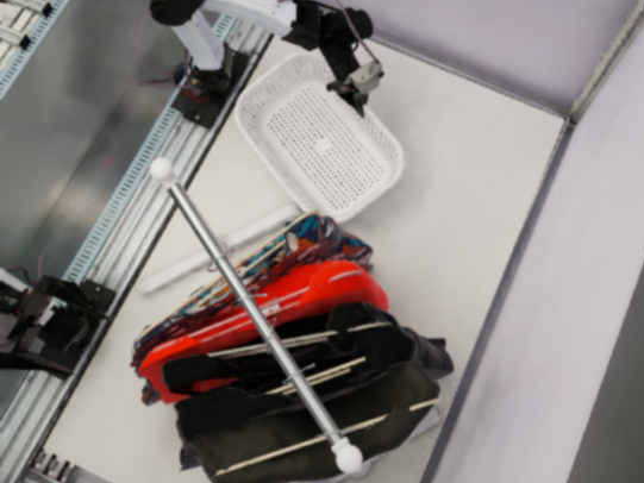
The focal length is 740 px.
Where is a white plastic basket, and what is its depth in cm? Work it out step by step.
Pixel: (369, 139)
Opposite edges: (266, 72), (371, 203)
Span in pixels = √((371 − 266)² + (203 − 72)²) = 168 px
True span ≈ 37.1 cm
Depth = focal length × true span ÷ span in pixels = 740 × 37.1 ÷ 168 = 163.4 cm
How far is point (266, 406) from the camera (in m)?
1.043
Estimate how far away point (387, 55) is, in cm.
176.1
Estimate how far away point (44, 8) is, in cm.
174.3
